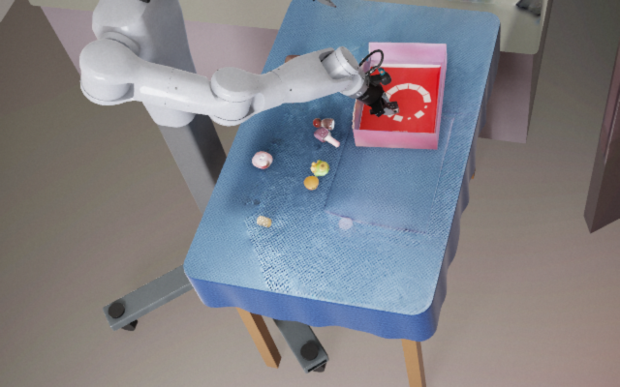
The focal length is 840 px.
**Give the depth of the open cardboard box at (402, 55) relative to the camera. Report lengths in feet.**
8.0 ft.

**Give the depth of point (199, 138) relative to the camera. Report lengths in feet.**
7.7 ft.

**Give the depth of point (170, 286) relative to the camera. Report lengths in feet.**
9.4 ft.

**Give the depth of point (509, 79) relative to the camera. Report lengths in feet.**
9.4 ft.

